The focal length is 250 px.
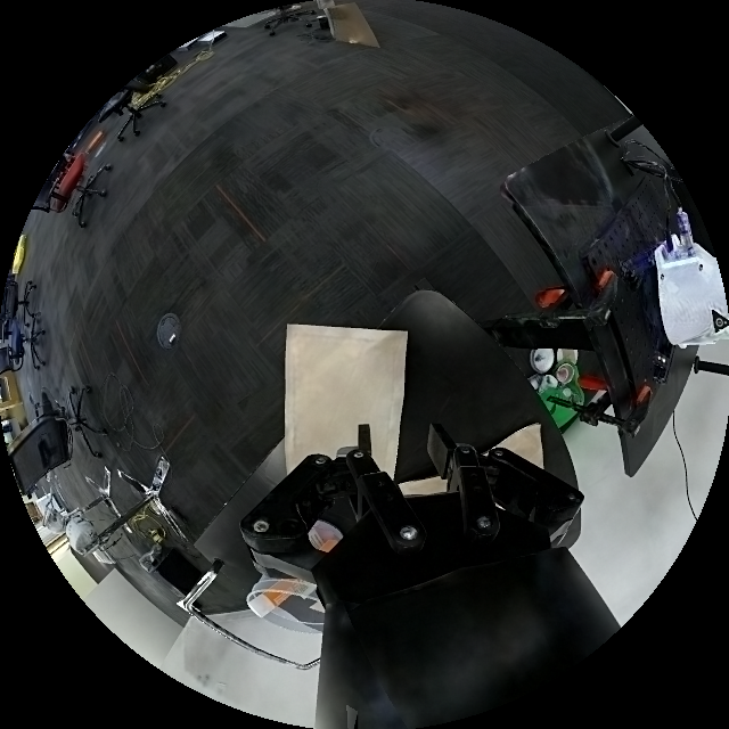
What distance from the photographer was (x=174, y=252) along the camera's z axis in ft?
3.83

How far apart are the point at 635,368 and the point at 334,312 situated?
1146 millimetres

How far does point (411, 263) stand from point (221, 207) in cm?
116.4

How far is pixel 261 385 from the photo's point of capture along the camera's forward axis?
124.3cm

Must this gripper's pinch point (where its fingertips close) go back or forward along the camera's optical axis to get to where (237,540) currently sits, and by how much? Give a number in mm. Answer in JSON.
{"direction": "forward", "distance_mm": 85}

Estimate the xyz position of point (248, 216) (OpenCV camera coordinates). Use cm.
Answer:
(-64.3, -82.0, 114.3)

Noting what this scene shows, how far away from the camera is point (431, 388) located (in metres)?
0.22

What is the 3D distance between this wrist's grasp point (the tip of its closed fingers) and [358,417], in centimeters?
6.5

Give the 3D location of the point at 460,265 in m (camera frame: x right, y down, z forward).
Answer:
(0.487, -0.499, 1.154)

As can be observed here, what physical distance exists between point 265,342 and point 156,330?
32.67 inches

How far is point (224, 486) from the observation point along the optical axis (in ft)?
4.35

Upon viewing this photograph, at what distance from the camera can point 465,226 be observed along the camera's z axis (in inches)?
44.38

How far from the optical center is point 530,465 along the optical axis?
0.326ft

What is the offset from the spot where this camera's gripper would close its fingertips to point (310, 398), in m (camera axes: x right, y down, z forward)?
(-0.072, -0.019, 0.056)

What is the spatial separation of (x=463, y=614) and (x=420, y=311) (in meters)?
0.21

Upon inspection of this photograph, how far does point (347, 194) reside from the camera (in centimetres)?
112.3

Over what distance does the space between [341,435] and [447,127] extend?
1.85 m

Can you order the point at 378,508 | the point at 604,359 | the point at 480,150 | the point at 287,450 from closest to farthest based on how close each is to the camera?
the point at 378,508, the point at 287,450, the point at 604,359, the point at 480,150

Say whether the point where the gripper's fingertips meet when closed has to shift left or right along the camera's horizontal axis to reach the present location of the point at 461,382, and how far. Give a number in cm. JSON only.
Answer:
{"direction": "right", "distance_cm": 6.7}

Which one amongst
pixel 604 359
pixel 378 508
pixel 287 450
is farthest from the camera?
pixel 604 359

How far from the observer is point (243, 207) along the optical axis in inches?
44.72

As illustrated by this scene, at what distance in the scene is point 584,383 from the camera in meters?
0.39

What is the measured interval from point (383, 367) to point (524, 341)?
1.828ft

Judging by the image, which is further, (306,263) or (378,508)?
(306,263)

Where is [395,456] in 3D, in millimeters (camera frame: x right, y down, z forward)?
(30, 87, 229)

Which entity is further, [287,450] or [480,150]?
[480,150]

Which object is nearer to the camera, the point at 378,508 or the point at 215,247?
the point at 378,508
